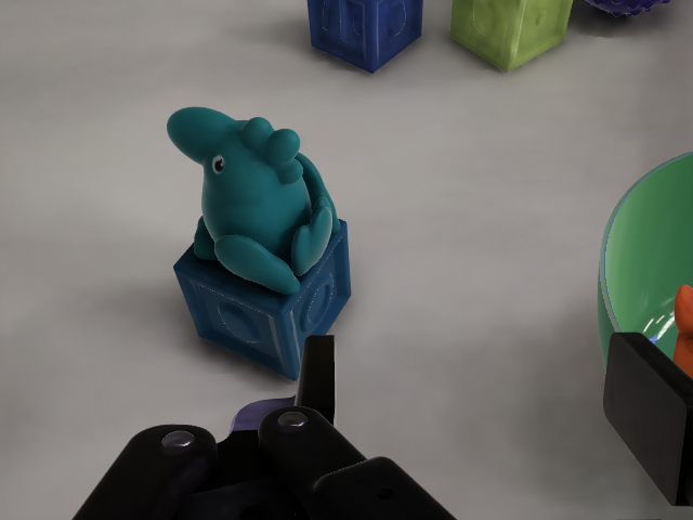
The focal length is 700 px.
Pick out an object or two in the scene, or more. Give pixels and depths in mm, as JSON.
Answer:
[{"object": "teal toy", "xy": [283, 229], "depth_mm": 262}]

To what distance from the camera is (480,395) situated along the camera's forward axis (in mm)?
301

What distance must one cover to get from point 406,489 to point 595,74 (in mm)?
404

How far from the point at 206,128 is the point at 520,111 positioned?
0.773ft

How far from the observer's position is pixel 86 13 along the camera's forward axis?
0.507 metres

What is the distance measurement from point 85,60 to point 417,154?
0.240 metres

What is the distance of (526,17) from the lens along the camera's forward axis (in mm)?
422

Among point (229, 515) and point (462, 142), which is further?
point (462, 142)

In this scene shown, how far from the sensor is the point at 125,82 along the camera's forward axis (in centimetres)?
45.3

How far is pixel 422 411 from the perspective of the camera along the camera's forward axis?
298mm

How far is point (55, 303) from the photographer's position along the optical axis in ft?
1.123

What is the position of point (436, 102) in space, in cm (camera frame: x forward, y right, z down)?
(42.7, 5.5, -9.6)

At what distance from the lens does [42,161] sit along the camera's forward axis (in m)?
0.408

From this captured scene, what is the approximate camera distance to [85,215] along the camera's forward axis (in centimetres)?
37.9

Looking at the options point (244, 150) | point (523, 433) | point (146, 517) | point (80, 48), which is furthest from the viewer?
point (80, 48)

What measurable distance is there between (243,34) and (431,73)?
13.6 cm

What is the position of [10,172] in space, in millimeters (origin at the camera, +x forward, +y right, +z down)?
(403, -194, -50)

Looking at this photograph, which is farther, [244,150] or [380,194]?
[380,194]
